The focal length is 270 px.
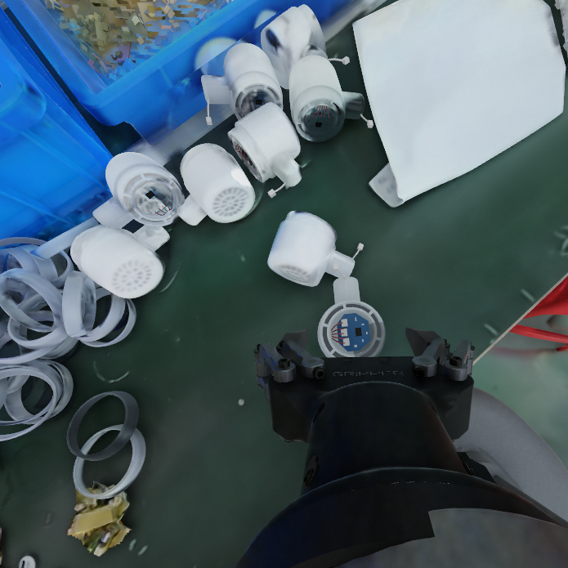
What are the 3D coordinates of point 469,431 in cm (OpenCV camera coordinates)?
(49.1, 38.6, 55.6)

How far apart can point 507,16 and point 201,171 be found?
0.430 m

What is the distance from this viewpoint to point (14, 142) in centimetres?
28.8

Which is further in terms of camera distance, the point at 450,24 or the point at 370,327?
the point at 450,24

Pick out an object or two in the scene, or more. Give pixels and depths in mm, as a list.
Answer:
- white housing (346, 318): 218 mm
- white sheet (441, 67): 328 mm

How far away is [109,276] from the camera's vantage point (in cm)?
28.5

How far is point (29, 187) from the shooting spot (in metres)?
0.333

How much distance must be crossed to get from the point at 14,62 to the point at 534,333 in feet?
3.734

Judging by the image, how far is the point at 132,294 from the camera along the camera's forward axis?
0.309 m

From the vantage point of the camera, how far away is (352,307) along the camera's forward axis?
217mm

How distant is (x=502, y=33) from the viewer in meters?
0.323

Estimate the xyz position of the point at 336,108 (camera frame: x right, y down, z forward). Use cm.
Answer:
(6.8, -18.1, 30.4)

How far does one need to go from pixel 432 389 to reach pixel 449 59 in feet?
1.385

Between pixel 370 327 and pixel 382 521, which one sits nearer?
pixel 382 521

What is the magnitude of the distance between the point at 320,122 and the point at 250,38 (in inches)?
5.00

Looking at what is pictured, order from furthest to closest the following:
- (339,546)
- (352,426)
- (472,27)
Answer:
(472,27) → (352,426) → (339,546)

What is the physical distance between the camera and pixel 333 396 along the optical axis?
8.7cm

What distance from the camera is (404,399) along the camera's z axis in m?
0.073
